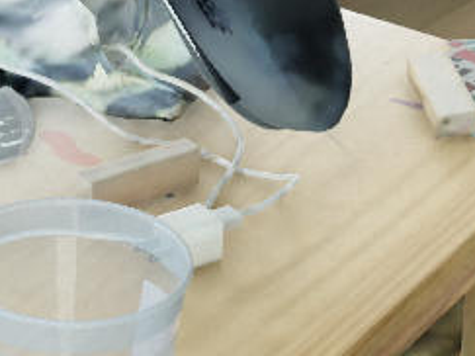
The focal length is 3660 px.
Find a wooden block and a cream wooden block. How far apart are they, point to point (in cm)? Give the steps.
Wooden block: pixel (116, 186), depth ≈ 198.7 cm
Cream wooden block: pixel (448, 122), depth ≈ 209.0 cm
Offset in the image plane ≈ 18.8 cm
Depth offset = 209.0 − 198.7 = 10.3 cm
Total distance = √(offset in the image plane² + depth offset²) = √(18.8² + 10.3²) = 21.4 cm
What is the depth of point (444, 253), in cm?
197.8
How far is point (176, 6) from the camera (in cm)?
174.7
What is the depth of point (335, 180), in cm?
204.3
